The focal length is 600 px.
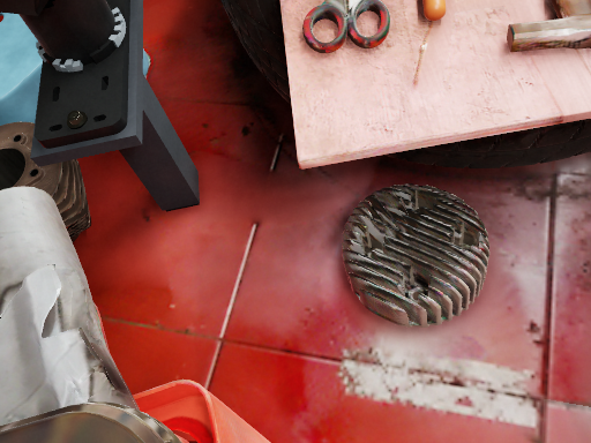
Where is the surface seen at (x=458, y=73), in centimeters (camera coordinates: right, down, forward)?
(11.6, -10.5, 42.8)

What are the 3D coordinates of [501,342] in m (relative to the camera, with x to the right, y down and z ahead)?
(0.188, 0.110, 0.552)

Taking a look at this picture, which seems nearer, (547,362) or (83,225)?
(547,362)

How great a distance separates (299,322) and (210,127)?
0.285 meters

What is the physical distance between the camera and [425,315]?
0.541 metres

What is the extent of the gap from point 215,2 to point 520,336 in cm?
61.1

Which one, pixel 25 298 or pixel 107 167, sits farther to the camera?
pixel 107 167

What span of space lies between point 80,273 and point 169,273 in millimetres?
336

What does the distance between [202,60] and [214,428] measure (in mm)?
601

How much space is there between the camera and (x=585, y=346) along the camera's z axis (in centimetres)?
53.6

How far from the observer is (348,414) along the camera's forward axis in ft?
1.790

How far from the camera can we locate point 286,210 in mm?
666

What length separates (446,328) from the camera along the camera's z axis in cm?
56.8

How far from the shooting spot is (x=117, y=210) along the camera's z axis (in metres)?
0.712

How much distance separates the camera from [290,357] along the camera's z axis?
1.912 feet

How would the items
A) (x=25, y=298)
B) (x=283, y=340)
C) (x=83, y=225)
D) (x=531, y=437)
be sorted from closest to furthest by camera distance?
(x=25, y=298), (x=531, y=437), (x=283, y=340), (x=83, y=225)

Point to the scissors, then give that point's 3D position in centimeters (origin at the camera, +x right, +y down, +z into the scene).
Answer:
(353, 9), at (4.5, -16.3, 46.6)

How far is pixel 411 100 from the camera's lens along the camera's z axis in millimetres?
423
